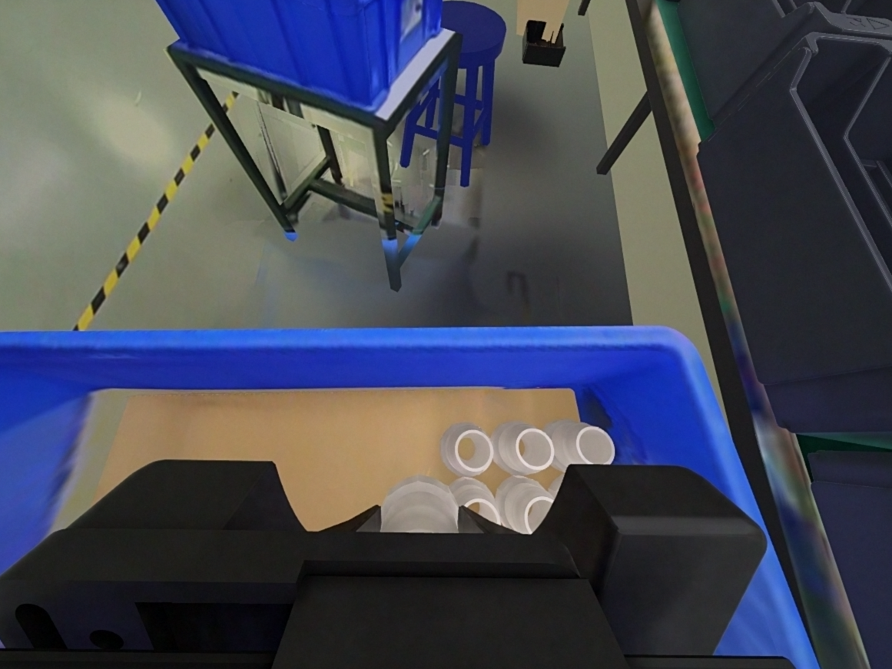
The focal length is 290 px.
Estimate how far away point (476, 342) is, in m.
0.182
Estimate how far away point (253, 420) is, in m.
0.275
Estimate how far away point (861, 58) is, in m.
0.199
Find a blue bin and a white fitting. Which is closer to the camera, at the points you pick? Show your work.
Blue bin: at (243, 14), depth ≈ 47.6 cm
White fitting: at (532, 438), depth ≈ 24.5 cm
Compare the depths: 24.5 < 47.6
Closer to the camera: white fitting
